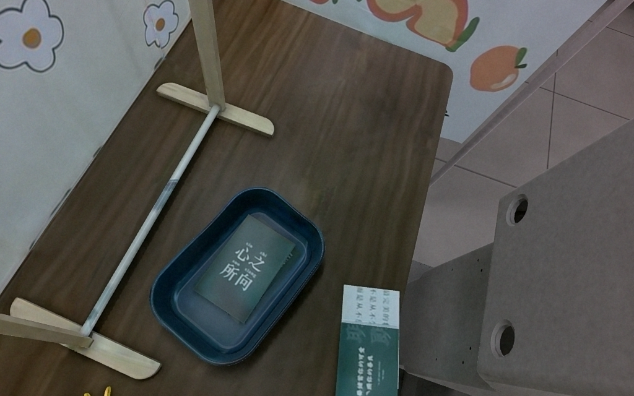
distance from camera to the dark blue plastic tray at (215, 330):
22 in
the wooden clothesline stand at (27, 317) z distance from camera:
20 in
the green postcard at (293, 253) or pixel (434, 205) farther away:
pixel (434, 205)
range the dark blue plastic tray at (215, 330) to the green postcard at (293, 253):
6 in
pixel (434, 205)–the wooden clothesline stand at (27, 317) distance:
53 in
greater camera distance (pixel (324, 362), pixel (231, 31)):
pixel (231, 31)
line length pixel (231, 31) to pixel (168, 388):
26 in
estimated depth of pixel (160, 160):
25 in
